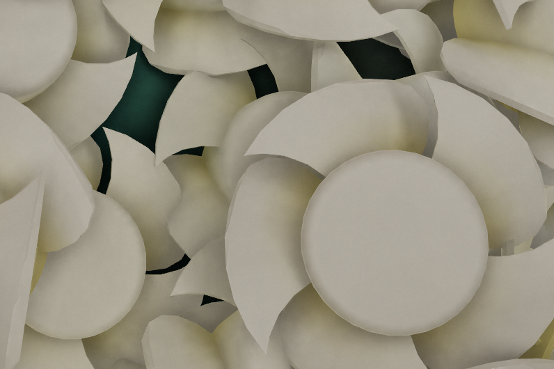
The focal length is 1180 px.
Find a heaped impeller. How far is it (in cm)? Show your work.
Position in the image: (335, 289)
Opposite edges: (227, 222), (544, 222)
Size in the image = 544 − 227 = 317 px
Physical size ≈ 4.5 cm
Distance from the camera = focal length × physical size / size in the image = 1180 × 4.5 / 317 = 16.8 cm
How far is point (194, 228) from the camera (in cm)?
20.3
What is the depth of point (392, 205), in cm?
15.6
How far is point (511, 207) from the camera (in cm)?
16.6
